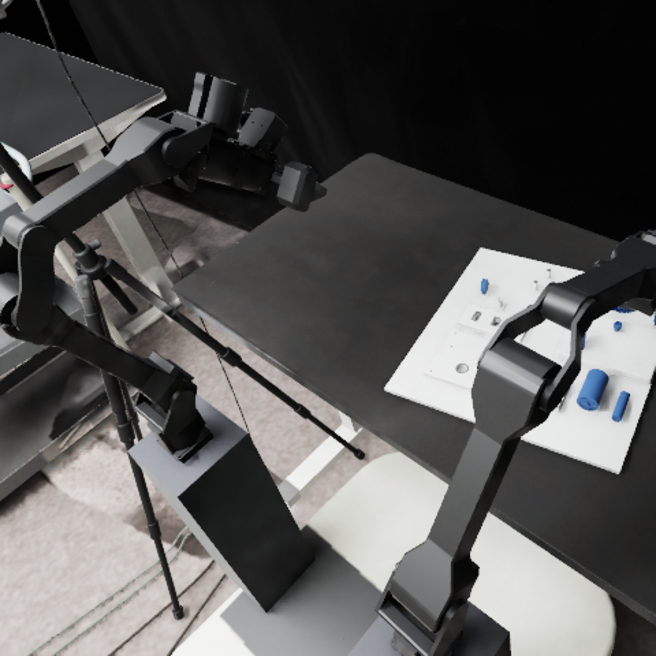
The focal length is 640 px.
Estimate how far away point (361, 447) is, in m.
1.901
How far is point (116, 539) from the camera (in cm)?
178.6
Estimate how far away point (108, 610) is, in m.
1.646
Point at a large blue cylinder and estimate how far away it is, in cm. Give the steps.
Position in the image: (595, 392)
Edges: (584, 409), (600, 370)
Span in pixels = √((600 − 584)² + (409 − 370)²) = 42 px
Actual span ≈ 6.4 cm
Distance from the camera = focal length × actual span / span in pixels = 640 × 6.4 / 42 = 97.5 cm
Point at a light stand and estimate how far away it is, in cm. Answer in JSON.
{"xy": [90, 301], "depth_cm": 123.1}
